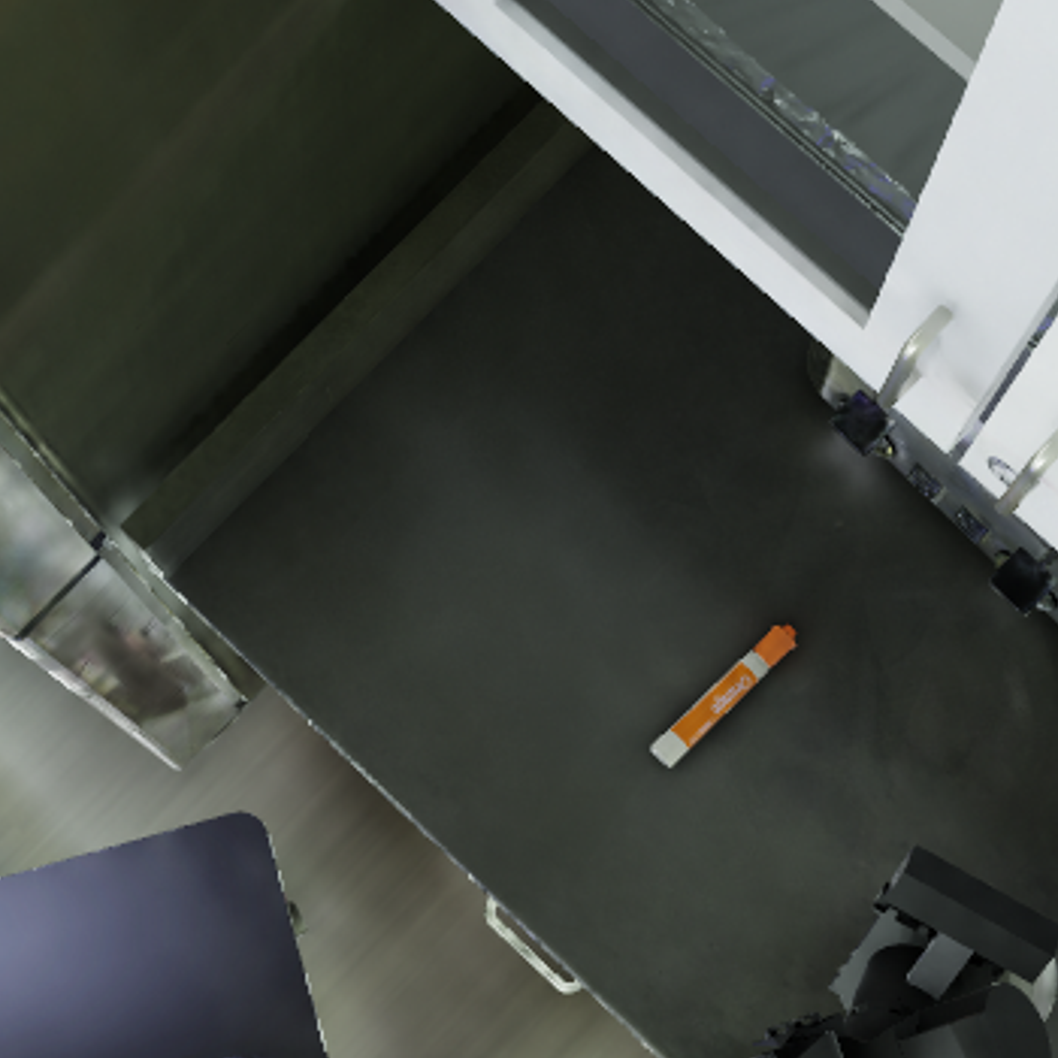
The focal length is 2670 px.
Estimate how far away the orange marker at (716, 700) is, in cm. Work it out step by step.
True size ≈ 9.2 cm
Endpoints: (659, 757), (761, 658)
Apparent size = √((761 - 659)² + (757 - 658)²) = 142 px
Depth = focal length · true size / apparent size = 2670 · 9.2 / 142 = 173.0 cm
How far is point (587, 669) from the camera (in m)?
1.749
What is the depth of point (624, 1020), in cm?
170.2
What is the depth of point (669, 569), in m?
1.758
